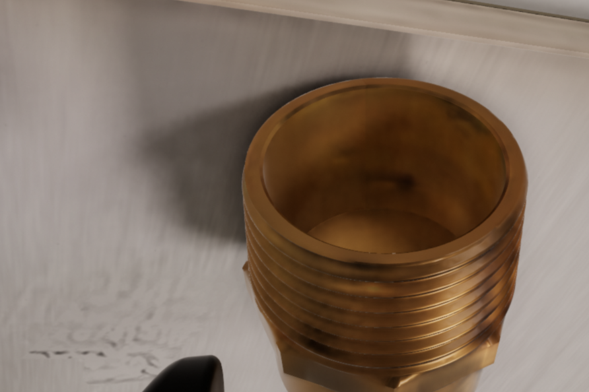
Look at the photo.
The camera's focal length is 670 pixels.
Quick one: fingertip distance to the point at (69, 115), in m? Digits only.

0.048

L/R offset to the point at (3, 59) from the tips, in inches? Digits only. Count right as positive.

-1.6

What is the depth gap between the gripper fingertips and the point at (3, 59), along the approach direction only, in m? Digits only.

0.028

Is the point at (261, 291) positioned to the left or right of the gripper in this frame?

left

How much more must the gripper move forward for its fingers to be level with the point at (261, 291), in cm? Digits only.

0.9

